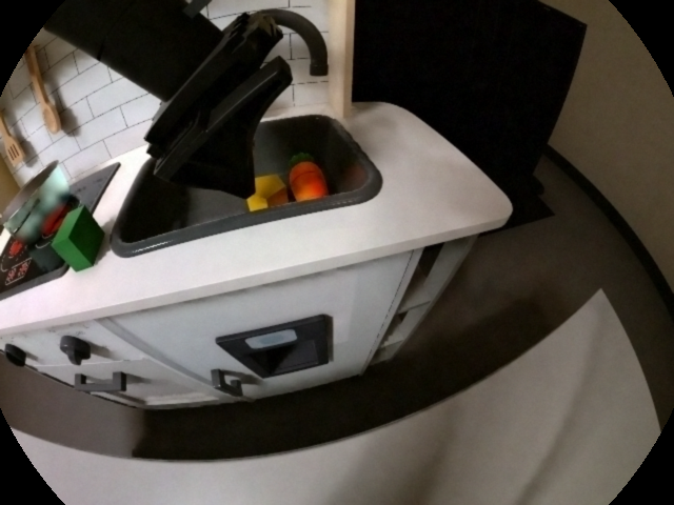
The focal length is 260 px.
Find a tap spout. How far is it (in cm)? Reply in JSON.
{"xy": [296, 21], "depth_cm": 18.1}
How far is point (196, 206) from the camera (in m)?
0.27
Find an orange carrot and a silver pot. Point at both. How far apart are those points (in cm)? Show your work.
Orange carrot: at (303, 185), depth ≈ 24.2 cm
Silver pot: at (53, 196), depth ≈ 16.2 cm
Gap across the image ≈ 30.5 cm
Depth gap = 24.2 − 16.2 = 8.0 cm
Total distance = √(gap across the image² + depth gap²) = √(30.5² + 8.0²) = 31.5 cm
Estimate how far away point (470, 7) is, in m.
0.65
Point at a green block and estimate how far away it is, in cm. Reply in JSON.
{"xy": [73, 247], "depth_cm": 12.2}
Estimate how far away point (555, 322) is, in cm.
67.1
